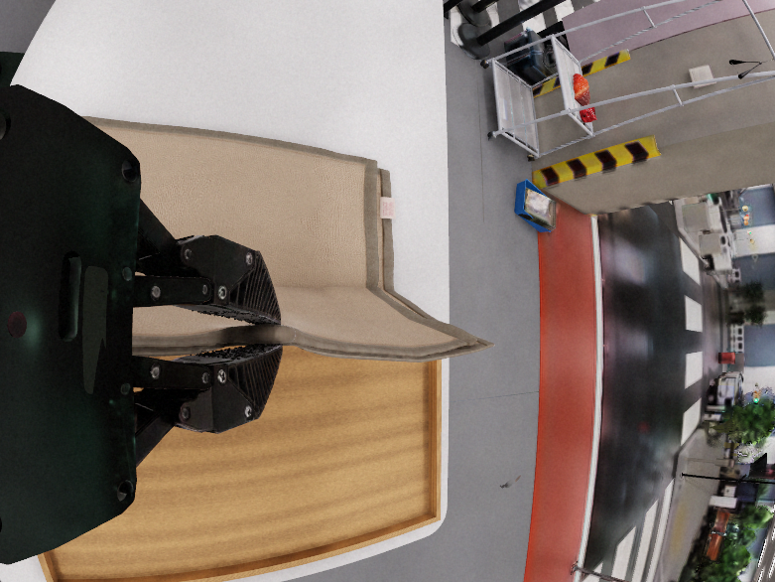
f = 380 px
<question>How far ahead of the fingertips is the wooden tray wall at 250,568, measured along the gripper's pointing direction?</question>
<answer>5.0 inches</answer>
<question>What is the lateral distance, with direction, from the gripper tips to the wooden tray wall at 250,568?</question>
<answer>4.3 inches to the left</answer>
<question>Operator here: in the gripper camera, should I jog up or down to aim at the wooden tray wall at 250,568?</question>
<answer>down</answer>
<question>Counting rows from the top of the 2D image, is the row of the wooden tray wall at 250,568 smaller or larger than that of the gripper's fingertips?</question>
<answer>larger</answer>
